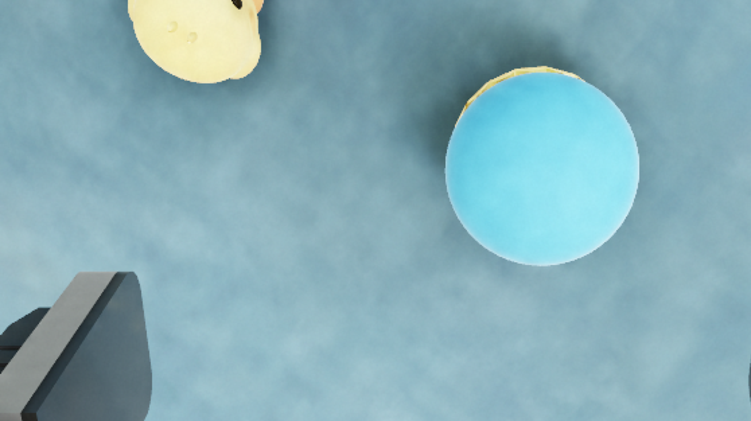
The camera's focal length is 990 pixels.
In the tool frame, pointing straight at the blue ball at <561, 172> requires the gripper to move down.
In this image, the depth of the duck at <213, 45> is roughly 0.252 m.
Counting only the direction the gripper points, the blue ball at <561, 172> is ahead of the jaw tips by 0.094 m.
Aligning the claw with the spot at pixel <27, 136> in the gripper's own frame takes 0.121 m left and 0.021 m down.
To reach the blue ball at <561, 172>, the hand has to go right.
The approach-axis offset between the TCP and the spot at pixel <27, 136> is 0.151 m.
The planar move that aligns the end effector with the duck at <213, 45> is 0.058 m left and 0.012 m up.
